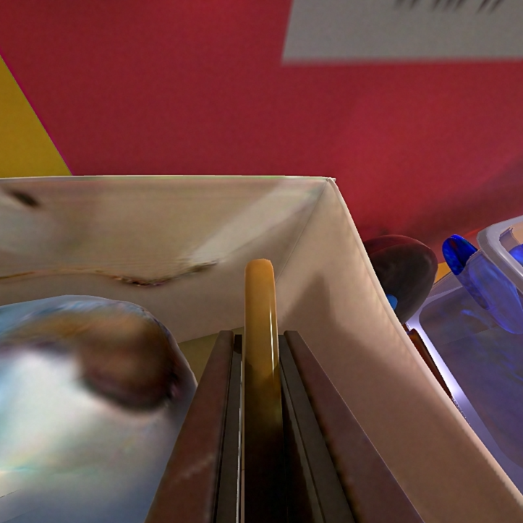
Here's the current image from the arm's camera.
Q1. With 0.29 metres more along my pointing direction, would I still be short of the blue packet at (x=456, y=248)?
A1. no

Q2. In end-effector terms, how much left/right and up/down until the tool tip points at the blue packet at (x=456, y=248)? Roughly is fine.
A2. right by 0.19 metres, up by 0.03 metres

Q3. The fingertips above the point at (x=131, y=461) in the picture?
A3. yes

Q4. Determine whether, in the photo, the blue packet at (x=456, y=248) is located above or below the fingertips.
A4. above

